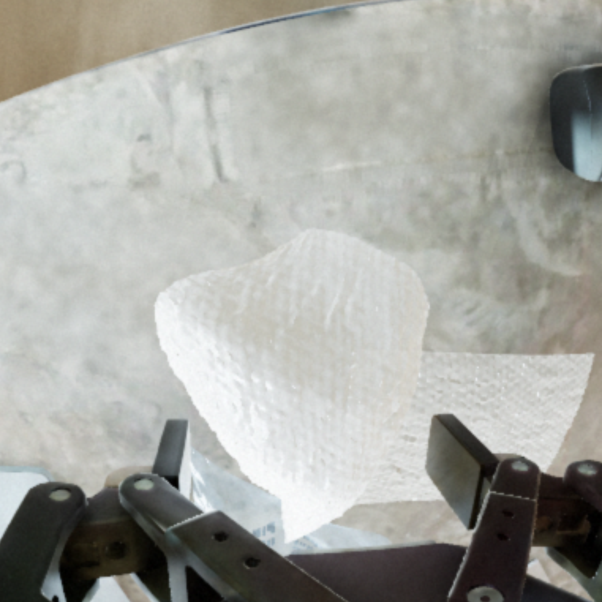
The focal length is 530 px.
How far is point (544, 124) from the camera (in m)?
0.184
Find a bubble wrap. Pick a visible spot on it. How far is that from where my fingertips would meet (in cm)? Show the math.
Where the fingertips would meet: at (308, 432), depth ≈ 17.0 cm
Bubble wrap: at (255, 362), depth ≈ 13.8 cm
Ahead = object depth - fingertip depth = 13.8 - 17.0 = -3.2 cm
Right of the fingertips ≈ -1.6 cm
Down from the fingertips ≈ -2.8 cm
Total distance = √(ahead² + right² + down²) = √((-3.2)² + (-1.6)² + (-2.8)²) = 4.5 cm
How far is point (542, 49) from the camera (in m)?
0.173
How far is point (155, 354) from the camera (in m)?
0.199
